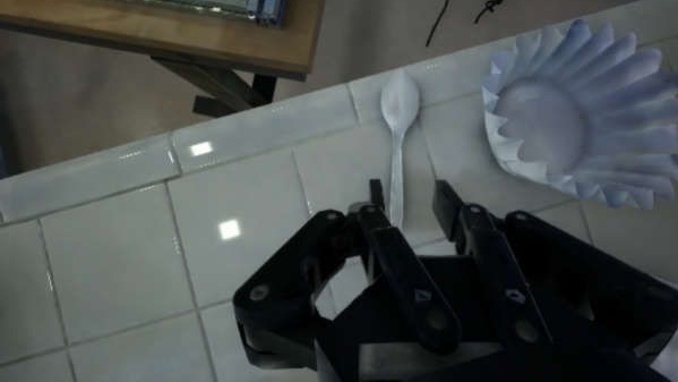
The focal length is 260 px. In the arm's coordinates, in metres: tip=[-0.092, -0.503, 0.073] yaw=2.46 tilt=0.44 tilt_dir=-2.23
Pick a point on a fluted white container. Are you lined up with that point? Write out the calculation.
Fluted white container: pixel (594, 125)
Going straight down, the gripper lands at: (397, 191)
Gap right in the image ≈ 0.164 m
Gap up in the image ≈ 0.055 m
Image right, in the arm's axes = (cos(yaw), sin(yaw)) = (cos(2.46), sin(2.46)) = (-0.777, 0.630)
Image up, in the arm's axes = (-sin(yaw), cos(yaw)) = (-0.630, -0.777)
Move = gap right × image right + gap up × image up = 0.164 × (-0.777, 0.630) + 0.055 × (-0.630, -0.777) = (-0.162, 0.061) m
Goal = tip + move = (-0.092, -0.503) + (-0.162, 0.061) = (-0.254, -0.442) m
Distance to move = √((-0.162)² + 0.061²) = 0.173 m
Lined up (within 0.02 m)? 0.173 ≥ 0.02, so no
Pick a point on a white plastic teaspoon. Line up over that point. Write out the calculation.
White plastic teaspoon: pixel (403, 104)
Going straight down, the gripper lands at: (397, 191)
Gap right in the image ≈ 0.005 m
Gap up in the image ≈ 0.070 m
Image right, in the arm's axes = (cos(yaw), sin(yaw)) = (cos(2.46), sin(2.46)) = (-0.777, 0.630)
Image up, in the arm's axes = (-sin(yaw), cos(yaw)) = (-0.630, -0.777)
Move = gap right × image right + gap up × image up = 0.005 × (-0.777, 0.630) + 0.070 × (-0.630, -0.777) = (-0.048, -0.051) m
Goal = tip + move = (-0.092, -0.503) + (-0.048, -0.051) = (-0.140, -0.554) m
Distance to move = √((-0.048)² + (-0.051)²) = 0.070 m
Lined up before moving (within 0.02 m)? 0.070 ≥ 0.02, so no
